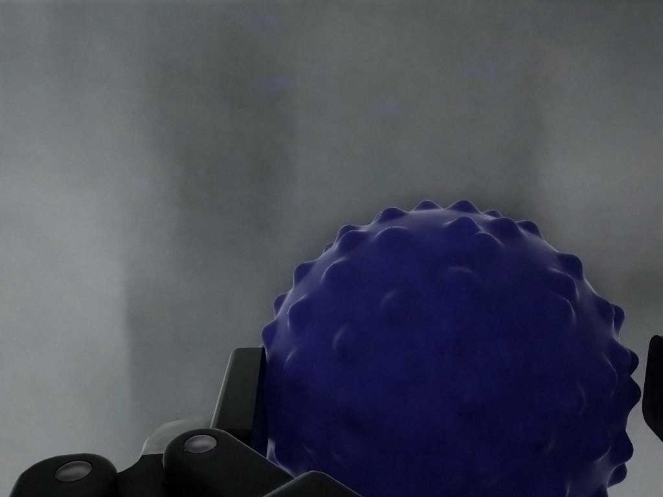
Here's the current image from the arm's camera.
distance camera point (x=208, y=347)
In centimetres, please. Return JSON.
Answer:
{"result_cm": 20.3}
distance camera point (x=83, y=87)
In centimetres, please. Return JSON.
Answer:
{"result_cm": 18.2}
distance camera point (x=404, y=114)
In centimetres, please. Return JSON.
Answer:
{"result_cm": 18.9}
distance camera point (x=256, y=288)
In centimetres, please. Return JSON.
Answer:
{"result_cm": 19.9}
distance camera point (x=411, y=182)
In centimetres, please. Return JSON.
Answer:
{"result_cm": 19.4}
distance camera point (x=637, y=169)
In centimetres, please. Return JSON.
Answer:
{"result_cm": 19.7}
Can you tell how far point (x=141, y=140) is from the camera? In centimetres, please. Return JSON.
Answer:
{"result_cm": 18.7}
I'm wondering how far point (x=208, y=347) is from point (x=141, y=140). In centimetres, please. Return JSON.
Answer:
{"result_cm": 6.2}
